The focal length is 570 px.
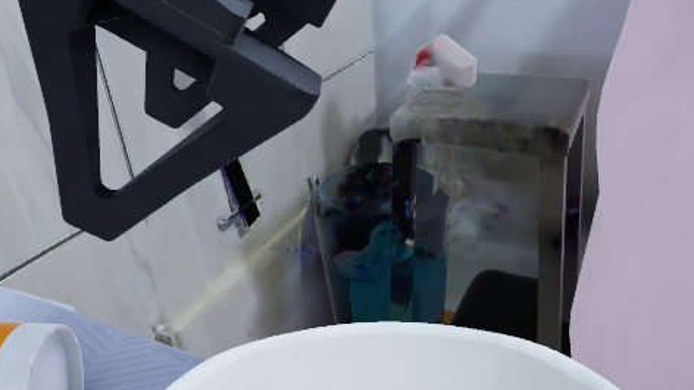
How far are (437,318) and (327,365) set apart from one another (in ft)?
3.473

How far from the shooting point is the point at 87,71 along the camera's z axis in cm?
13.3

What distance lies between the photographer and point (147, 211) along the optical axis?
0.152m

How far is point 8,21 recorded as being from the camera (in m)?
0.540

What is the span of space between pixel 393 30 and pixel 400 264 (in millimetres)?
564

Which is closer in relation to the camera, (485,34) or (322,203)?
(322,203)

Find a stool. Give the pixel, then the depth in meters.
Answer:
(490, 103), 0.802 meters

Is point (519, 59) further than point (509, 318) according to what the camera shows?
Yes

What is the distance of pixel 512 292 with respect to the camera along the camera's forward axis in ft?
3.706

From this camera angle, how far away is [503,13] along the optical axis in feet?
3.628

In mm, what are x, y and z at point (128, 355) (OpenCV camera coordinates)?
(-102, 75, 265)

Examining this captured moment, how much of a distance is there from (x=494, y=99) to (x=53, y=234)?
59.6 centimetres

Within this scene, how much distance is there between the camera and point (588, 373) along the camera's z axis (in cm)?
8.9

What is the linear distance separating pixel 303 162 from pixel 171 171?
91.9cm

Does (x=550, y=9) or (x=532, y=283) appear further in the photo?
(x=532, y=283)

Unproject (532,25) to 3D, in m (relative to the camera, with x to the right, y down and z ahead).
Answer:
(0.357, -0.324, 1.091)

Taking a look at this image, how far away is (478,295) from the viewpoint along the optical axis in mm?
1131

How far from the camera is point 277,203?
100.0cm

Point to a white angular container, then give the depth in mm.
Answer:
(460, 65), 761 mm
